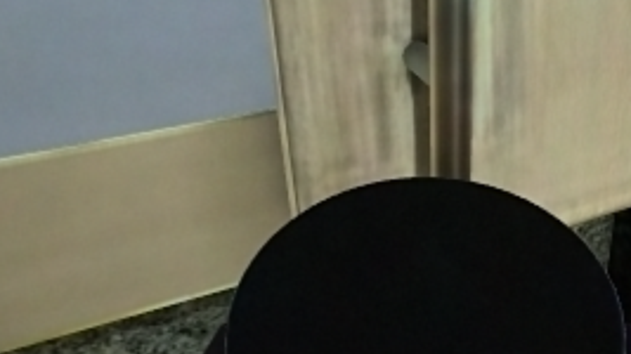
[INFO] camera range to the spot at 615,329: 8.8 cm
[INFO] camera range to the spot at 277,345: 9.6 cm
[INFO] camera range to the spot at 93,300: 21.7 cm
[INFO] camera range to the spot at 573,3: 17.7 cm
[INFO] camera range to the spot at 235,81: 22.0 cm
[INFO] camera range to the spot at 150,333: 58.6 cm
